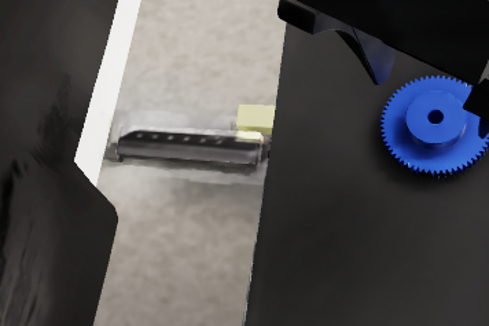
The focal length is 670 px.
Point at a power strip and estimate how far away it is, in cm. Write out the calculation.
Location: (214, 143)
Endpoints: (184, 162), (185, 128)
Size in the image = √((185 - 184)² + (162 - 128)²) = 34 px
Actual size ≈ 7.8 cm
Depth = focal length × actual size / size in the image = 670 × 7.8 / 34 = 153.7 cm
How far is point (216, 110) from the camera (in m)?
1.538
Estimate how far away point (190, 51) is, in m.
1.622
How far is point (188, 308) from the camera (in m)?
1.393
